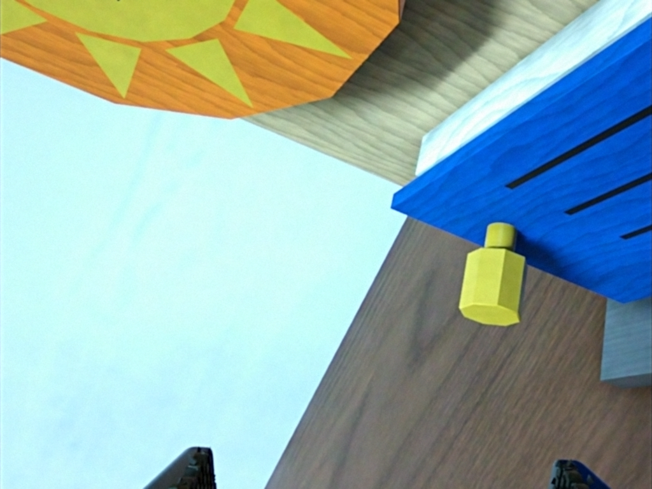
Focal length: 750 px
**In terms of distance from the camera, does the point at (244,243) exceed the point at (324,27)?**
Yep

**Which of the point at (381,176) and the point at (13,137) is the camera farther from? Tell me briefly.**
I'd go with the point at (13,137).

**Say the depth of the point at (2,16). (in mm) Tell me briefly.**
158 millimetres, roughly.

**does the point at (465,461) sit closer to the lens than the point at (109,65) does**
Nope

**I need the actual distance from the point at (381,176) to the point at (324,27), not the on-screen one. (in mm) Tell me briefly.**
About 96 millimetres.

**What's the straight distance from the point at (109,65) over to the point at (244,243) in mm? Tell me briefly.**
roughly 280 millimetres

